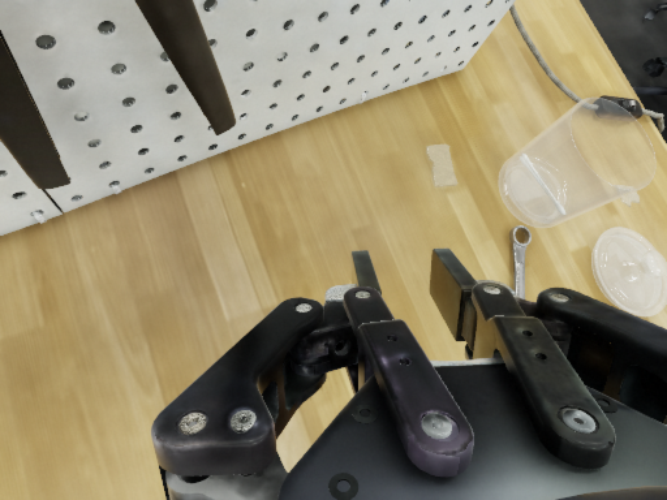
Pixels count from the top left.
How far from the camera would you say the silver wrench at (520, 263) is? -> 378 mm
Give an estimate of the distance between the clear jar lid at (618, 266) and the clear plastic cup at (589, 175). -> 140 mm
Guess how far the clear jar lid at (618, 266) is from the lens. -> 399 mm
